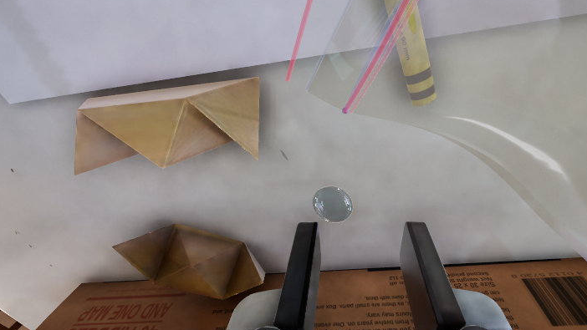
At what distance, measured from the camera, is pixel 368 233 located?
118mm

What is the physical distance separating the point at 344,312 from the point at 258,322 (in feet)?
0.224

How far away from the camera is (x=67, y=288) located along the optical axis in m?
0.183

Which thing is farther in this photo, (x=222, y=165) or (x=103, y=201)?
(x=103, y=201)

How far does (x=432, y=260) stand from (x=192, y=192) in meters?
0.105

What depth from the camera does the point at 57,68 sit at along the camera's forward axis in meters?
0.105

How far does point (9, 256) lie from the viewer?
0.173 meters

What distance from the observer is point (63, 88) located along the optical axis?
0.108 metres

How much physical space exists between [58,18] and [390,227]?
0.454 ft

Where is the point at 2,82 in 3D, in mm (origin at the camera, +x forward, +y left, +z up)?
(112, 94, 27)

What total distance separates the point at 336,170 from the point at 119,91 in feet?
0.274

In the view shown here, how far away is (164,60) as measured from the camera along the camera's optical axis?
9.6 centimetres

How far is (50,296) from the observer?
0.626ft

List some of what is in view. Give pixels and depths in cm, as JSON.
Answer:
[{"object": "glass gem", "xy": [335, 197], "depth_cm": 10.1}]

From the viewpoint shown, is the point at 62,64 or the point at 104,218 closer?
the point at 62,64

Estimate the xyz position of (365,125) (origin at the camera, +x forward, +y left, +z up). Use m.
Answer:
(0.093, -0.029, 0.015)

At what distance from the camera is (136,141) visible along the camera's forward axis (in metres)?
0.090

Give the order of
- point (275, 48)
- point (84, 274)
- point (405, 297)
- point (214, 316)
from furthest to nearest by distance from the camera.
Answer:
point (84, 274) > point (214, 316) > point (405, 297) > point (275, 48)
